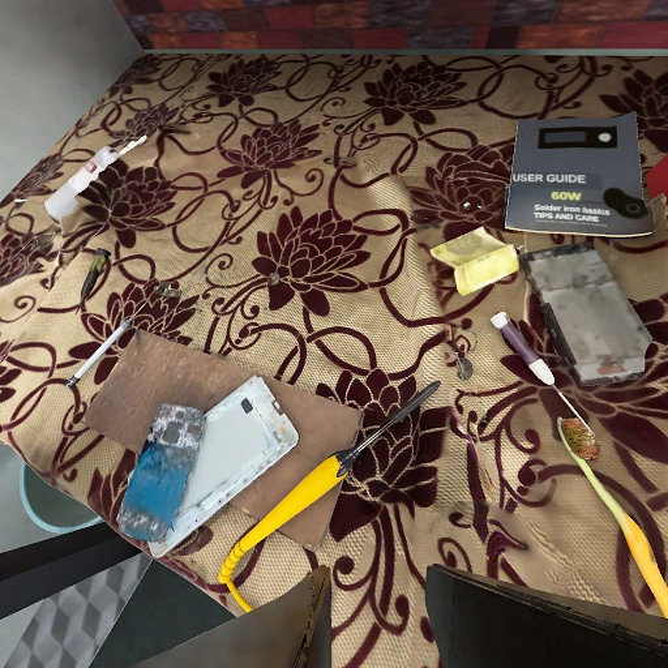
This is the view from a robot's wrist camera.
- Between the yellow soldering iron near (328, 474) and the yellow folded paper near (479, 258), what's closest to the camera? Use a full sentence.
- Looking at the yellow soldering iron near (328, 474) and the yellow folded paper near (479, 258), what sits nearer the lens is the yellow soldering iron.
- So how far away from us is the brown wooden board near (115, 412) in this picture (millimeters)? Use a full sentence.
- The estimated depth of the brown wooden board near (115, 412) from the camera is 292 millimeters.
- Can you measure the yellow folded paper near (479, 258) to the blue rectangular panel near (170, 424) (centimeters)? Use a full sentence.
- The straight-line distance between the yellow folded paper near (479, 258) and the blue rectangular panel near (170, 424) is 36.8 centimeters.
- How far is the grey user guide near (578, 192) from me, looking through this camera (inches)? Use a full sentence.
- Seen from the camera, the grey user guide near (578, 192) lies at a depth of 12.0 inches.
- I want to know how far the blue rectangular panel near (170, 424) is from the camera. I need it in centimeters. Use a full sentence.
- From where the picture was taken, the blue rectangular panel near (170, 424) is about 26.4 centimeters away.
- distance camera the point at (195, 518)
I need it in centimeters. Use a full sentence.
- Measured from the camera, the point at (195, 518) is 23.3 centimeters away.
